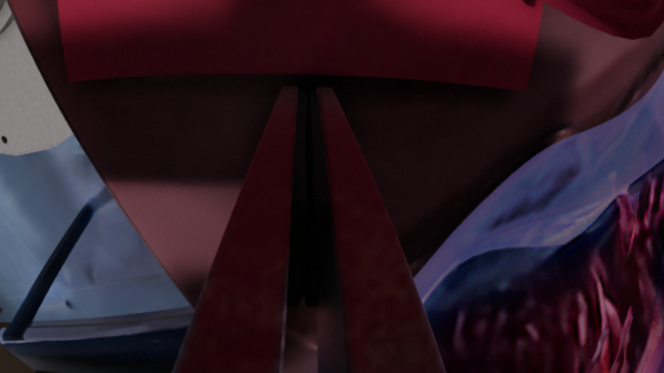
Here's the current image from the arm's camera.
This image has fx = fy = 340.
Query: Work out how much the end effector should move sideways and vertically to point at the point at (513, 133). Measure in metres.
Result: right: 0.069 and down: 0.001
Query: whats the distance to the point at (11, 128) from the gripper fingers
Measure in metres. Number only.
Result: 0.443
Query: How far in front of the tool tip does the point at (513, 133) sit along the approach axis, ignoring sideways offset in metres? Number only.
Result: 0.005
